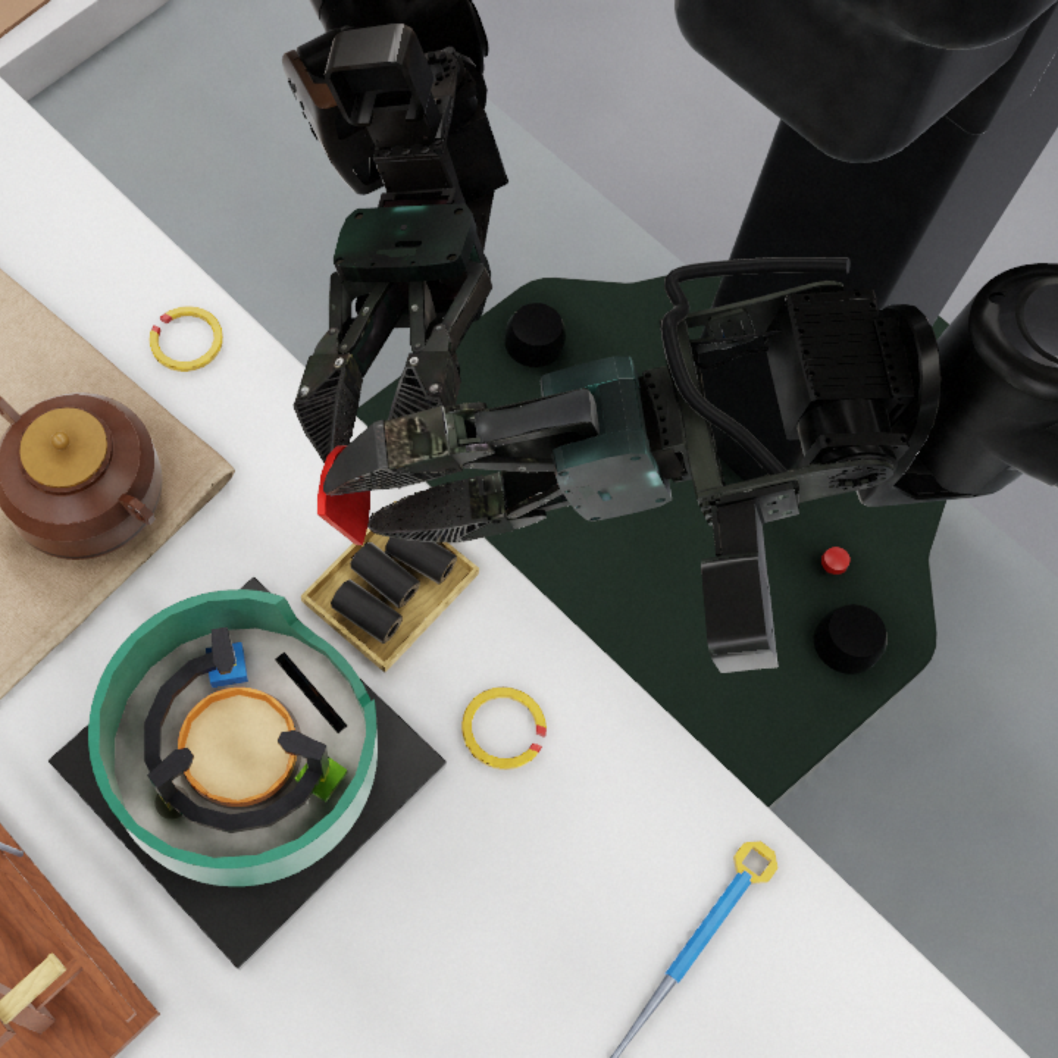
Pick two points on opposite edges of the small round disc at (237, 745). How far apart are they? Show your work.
True span ≈ 7.8 cm
Edges: (237, 687), (237, 806)
Span in the image = 806 - 687 = 119 px
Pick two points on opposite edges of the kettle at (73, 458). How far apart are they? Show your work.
True span ≈ 11.8 cm
Edges: (73, 392), (73, 559)
Span in the image = 559 - 392 = 167 px
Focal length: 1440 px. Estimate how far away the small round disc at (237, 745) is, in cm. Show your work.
Depth = focal length × true span / span in the image = 1440 × 7.8 / 119 = 94.4 cm
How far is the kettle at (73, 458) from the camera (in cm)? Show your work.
Depth = focal length × true span / span in the image = 1440 × 11.8 / 167 = 101.7 cm
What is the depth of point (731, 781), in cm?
95.8
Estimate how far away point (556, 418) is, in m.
0.688
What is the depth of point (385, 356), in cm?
201.0
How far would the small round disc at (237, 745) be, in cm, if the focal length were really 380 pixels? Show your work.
Depth = focal length × true span / span in the image = 380 × 7.8 / 119 = 24.9 cm
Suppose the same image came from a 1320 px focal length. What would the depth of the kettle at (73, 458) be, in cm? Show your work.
Depth = focal length × true span / span in the image = 1320 × 11.8 / 167 = 93.3 cm
